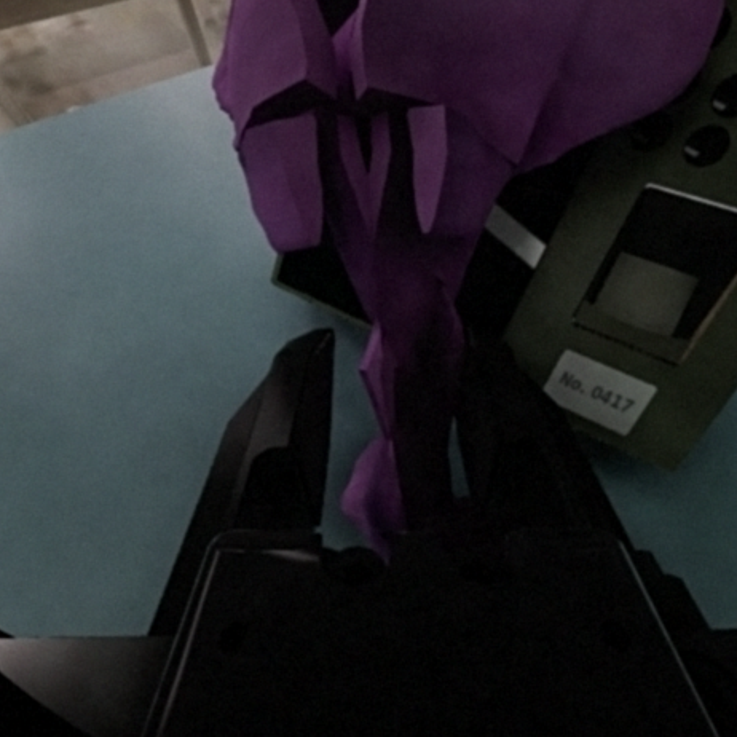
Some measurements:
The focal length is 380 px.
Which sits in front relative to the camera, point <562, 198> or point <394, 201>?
Looks like point <394, 201>.
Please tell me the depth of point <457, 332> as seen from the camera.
3.2 in.
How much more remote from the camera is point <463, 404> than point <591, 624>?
Estimated 2.3 in.
